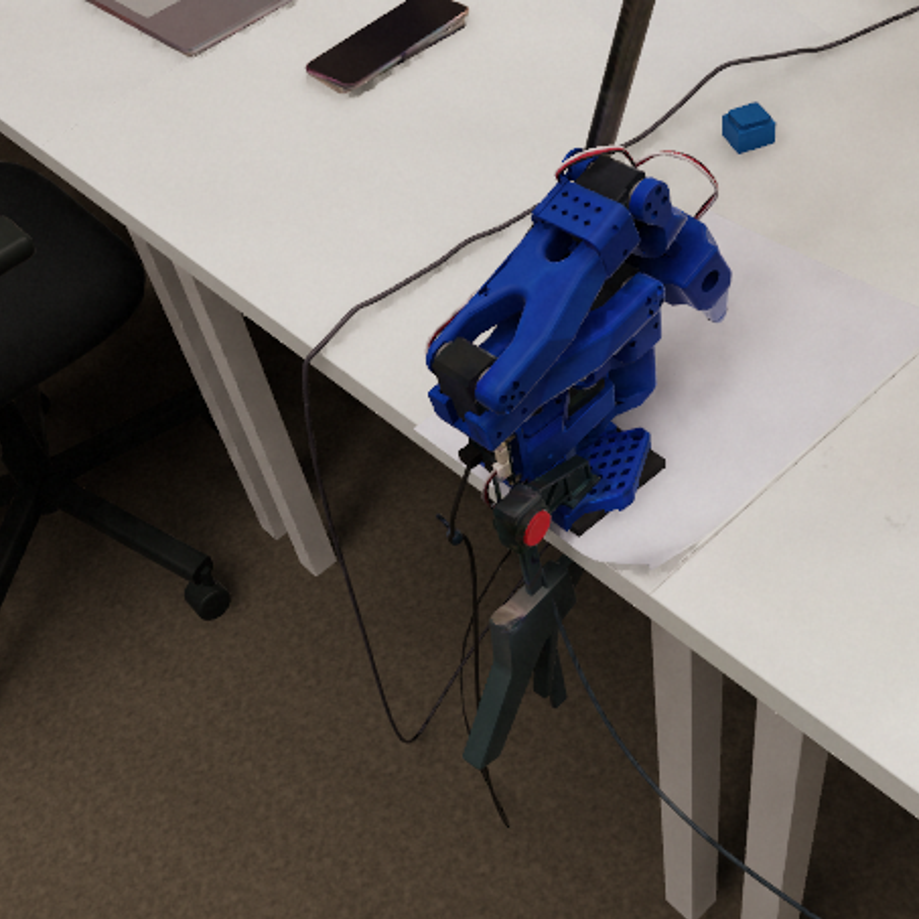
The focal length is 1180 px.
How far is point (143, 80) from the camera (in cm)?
121.5
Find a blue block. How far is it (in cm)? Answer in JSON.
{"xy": [753, 118], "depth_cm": 94.5}
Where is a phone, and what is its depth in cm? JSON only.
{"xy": [418, 19], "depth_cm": 116.6}
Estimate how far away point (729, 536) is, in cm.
71.7
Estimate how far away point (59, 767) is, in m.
1.57
